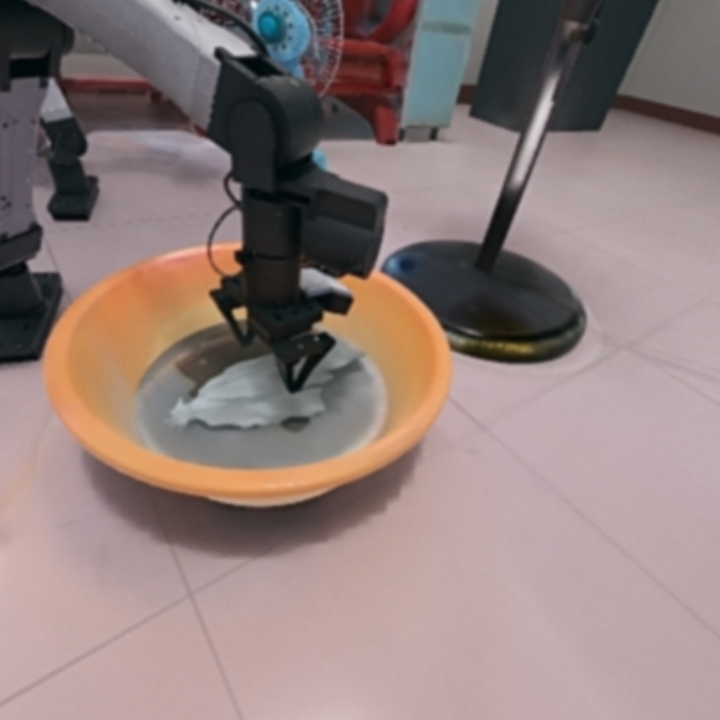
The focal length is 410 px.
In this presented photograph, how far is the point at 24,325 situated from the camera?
1.842 ft

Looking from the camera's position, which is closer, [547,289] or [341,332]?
[341,332]

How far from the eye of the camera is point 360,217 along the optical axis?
13.39 inches

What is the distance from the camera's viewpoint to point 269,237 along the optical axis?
367 millimetres

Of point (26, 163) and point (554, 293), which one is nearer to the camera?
point (26, 163)

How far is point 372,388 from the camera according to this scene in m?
0.541

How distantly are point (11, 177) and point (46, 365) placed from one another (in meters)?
0.224

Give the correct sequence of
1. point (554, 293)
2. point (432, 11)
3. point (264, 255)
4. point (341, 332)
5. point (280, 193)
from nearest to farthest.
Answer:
point (280, 193) < point (264, 255) < point (341, 332) < point (554, 293) < point (432, 11)

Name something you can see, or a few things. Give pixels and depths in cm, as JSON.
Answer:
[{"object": "small blue electric fan", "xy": [276, 13], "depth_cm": 100.9}, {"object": "pale blue cabinet", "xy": [433, 74], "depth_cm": 168.6}, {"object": "grey cloth", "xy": [262, 405], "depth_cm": 47.3}]

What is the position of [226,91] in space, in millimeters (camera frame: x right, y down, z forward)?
(-92, -187, 305)

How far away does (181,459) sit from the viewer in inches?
16.50

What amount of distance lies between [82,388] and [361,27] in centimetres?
184.7

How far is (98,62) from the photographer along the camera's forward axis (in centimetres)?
147.2

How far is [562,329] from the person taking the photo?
27.63 inches

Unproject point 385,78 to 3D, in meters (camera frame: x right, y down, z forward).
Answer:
(0.103, -1.012, 1.572)

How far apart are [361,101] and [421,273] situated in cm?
128.8

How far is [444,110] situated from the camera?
5.949 ft

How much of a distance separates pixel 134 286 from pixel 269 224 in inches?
9.58
